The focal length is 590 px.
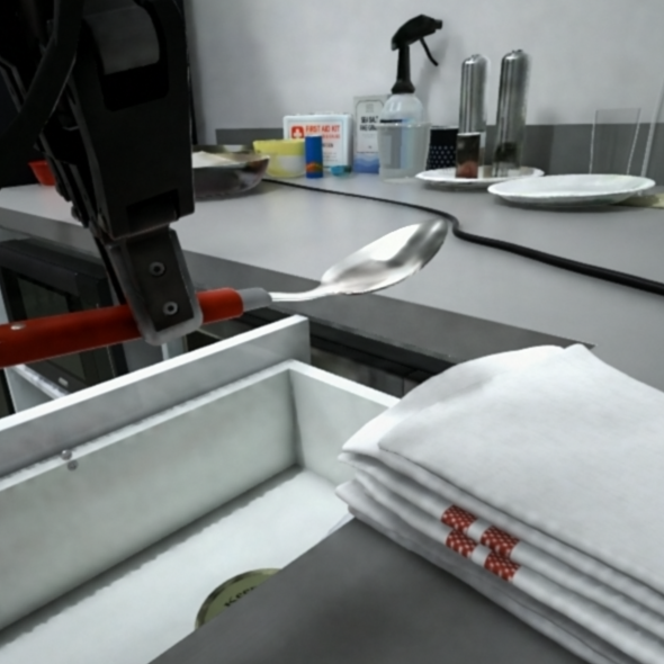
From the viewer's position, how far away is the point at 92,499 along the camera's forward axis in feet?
1.42

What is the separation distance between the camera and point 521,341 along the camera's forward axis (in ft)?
1.42

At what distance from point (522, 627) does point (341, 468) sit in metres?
0.37

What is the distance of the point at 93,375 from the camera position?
3.701 ft

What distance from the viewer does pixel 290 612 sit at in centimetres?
18.8

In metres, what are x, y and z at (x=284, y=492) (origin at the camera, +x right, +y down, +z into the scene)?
(-0.045, 0.152, 0.551)

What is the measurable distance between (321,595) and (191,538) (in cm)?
33.0

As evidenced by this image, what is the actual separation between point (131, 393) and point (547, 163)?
0.99 meters

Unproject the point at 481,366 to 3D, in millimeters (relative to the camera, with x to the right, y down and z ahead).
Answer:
(73, 17, 293)

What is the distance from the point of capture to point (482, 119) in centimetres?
113.0

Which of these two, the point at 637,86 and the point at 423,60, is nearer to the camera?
the point at 637,86

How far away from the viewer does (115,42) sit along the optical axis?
0.12 meters

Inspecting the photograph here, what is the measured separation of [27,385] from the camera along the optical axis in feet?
5.16

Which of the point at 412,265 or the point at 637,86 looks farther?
the point at 637,86

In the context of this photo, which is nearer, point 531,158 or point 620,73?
point 620,73

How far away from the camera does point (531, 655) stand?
172 mm

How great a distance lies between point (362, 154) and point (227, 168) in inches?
17.18

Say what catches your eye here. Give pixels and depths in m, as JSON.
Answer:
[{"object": "clear drinking glass", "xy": [609, 124], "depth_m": 1.009}, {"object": "white folded cloth", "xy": [624, 519], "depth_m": 0.184}, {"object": "red handled utensil", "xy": [391, 270], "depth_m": 0.262}, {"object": "clear plastic cup", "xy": [396, 143], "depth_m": 1.171}, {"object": "shaker", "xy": [514, 87], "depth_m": 1.058}, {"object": "white plate", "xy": [544, 191], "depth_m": 1.008}]
